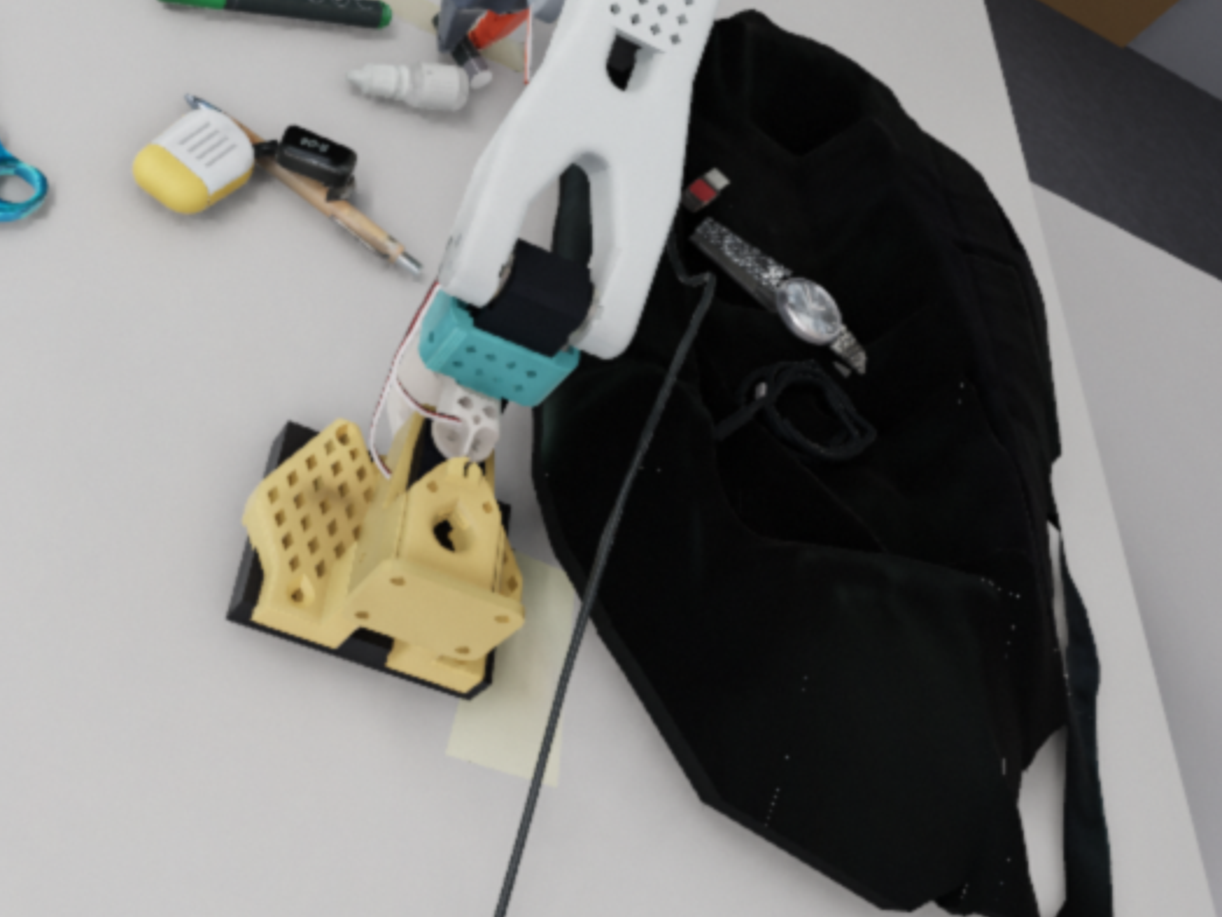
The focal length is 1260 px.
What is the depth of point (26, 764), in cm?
39.7
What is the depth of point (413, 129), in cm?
65.4
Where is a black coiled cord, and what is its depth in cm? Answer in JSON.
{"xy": [829, 449], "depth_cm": 61.9}
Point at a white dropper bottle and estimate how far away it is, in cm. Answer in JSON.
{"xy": [423, 92], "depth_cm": 64.7}
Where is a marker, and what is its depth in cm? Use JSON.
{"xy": [255, 3], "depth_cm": 63.5}
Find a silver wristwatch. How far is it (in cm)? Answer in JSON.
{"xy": [787, 297], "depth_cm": 65.7}
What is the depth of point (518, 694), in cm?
49.2
